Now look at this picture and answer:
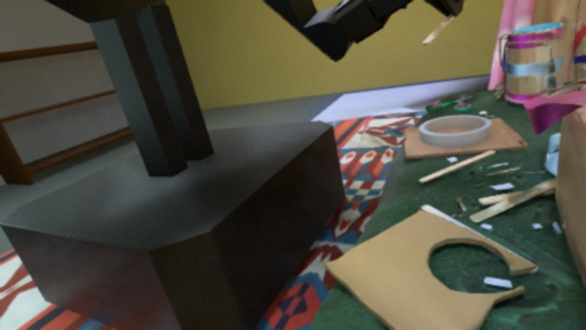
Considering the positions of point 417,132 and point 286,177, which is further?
point 286,177

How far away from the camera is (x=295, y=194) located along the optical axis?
2.251ft

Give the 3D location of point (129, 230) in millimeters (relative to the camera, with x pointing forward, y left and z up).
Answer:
(527, 258, -104)

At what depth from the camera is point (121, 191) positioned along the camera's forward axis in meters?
0.719

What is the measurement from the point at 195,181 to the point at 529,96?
24.81 inches

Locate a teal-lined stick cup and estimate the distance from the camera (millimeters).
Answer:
[540,56], 537 millimeters

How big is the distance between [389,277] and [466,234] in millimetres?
82

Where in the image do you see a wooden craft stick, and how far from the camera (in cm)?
[497,207], 31.7 cm

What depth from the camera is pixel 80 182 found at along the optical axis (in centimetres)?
86.2

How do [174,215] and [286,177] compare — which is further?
[286,177]

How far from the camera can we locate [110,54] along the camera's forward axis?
0.672 metres

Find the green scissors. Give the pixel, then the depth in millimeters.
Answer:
(460,104), 647 millimeters

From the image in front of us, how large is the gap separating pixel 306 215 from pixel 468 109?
382 millimetres

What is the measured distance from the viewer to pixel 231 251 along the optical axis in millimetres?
512

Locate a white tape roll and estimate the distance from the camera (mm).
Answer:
(448, 122), 541 mm

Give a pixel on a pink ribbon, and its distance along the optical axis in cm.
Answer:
[539,116], 24.3 cm

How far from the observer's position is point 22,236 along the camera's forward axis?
664 mm

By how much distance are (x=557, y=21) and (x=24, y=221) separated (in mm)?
1728

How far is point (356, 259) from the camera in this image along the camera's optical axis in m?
0.290

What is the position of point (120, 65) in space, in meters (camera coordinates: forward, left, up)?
(0.672, 0.347, 0.200)

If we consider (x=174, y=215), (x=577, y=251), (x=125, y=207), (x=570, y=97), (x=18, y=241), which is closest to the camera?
(x=577, y=251)

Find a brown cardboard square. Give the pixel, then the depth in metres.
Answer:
[414,147], 0.501 metres

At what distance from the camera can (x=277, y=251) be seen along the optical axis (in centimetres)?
62.4
